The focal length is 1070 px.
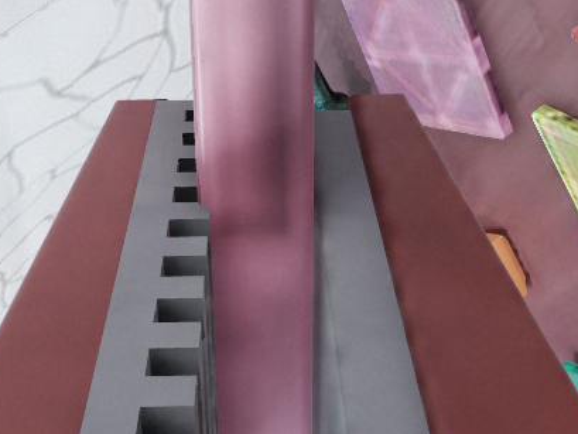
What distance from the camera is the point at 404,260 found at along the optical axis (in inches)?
1.98

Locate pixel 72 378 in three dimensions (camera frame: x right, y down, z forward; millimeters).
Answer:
(-8, 6, 41)

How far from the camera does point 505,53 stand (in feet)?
1.37

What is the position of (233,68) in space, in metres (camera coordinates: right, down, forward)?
(-0.003, -0.007, 0.052)

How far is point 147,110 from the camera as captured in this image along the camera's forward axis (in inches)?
2.72

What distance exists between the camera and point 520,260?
0.49 m

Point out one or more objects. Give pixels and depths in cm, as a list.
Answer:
- pink square tile (458,94): 44.5 cm

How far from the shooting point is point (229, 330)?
0.06 m

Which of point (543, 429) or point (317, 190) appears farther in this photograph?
point (317, 190)

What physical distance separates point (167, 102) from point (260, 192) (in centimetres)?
1.7

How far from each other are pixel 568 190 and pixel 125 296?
0.40 m

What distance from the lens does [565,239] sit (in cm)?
45.7

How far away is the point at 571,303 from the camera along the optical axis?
18.99 inches

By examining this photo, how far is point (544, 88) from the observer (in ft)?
1.35

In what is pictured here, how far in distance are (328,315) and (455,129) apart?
42.0 centimetres
